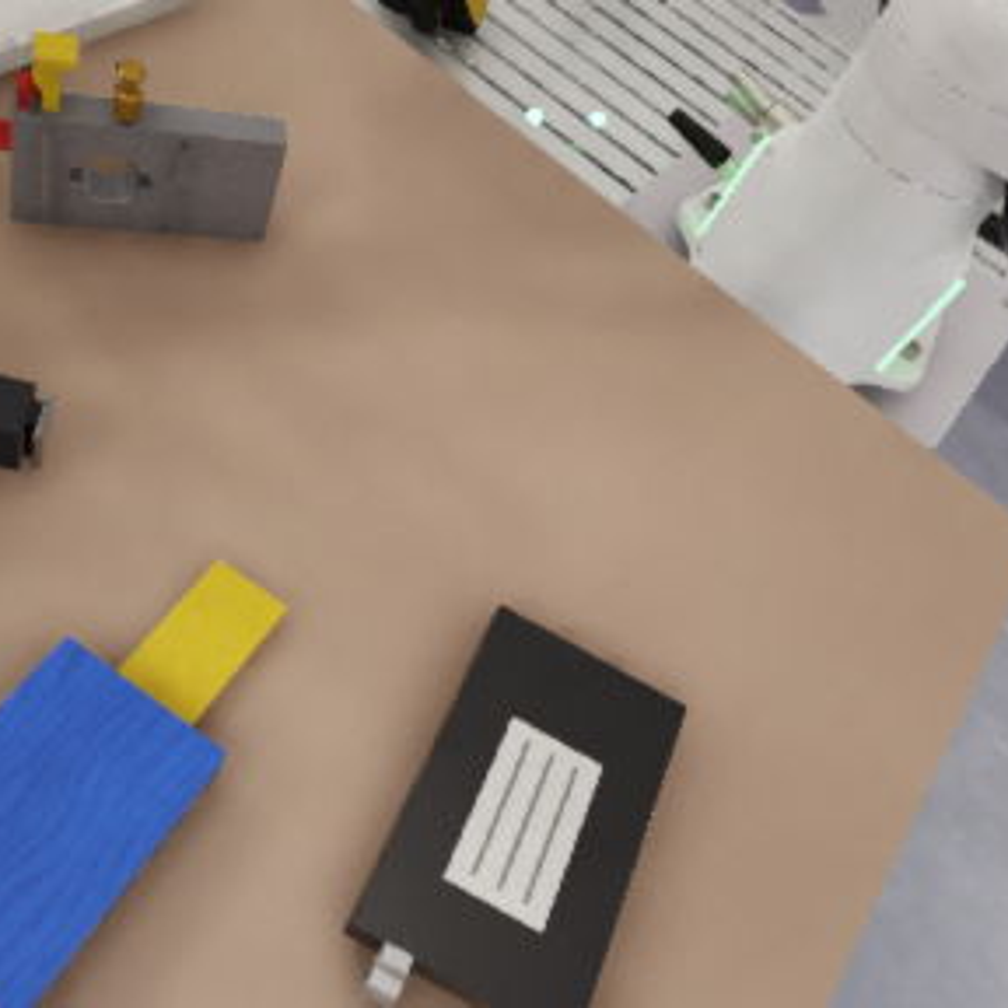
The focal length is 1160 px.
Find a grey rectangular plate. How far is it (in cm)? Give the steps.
Location: (169, 187)
Opposite edges: (7, 119), (276, 186)
Size in the image = sqrt((276 - 7)^2 + (186 - 119)^2) = 277 px
Physical size: about 10.6 cm
Distance = focal length * physical size / size in the image = 1160 * 10.6 / 277 = 44.4 cm
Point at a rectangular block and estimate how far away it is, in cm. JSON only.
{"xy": [54, 761], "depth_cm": 33.6}
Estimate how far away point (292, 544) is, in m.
0.42
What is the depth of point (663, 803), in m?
0.40
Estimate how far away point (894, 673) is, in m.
0.46
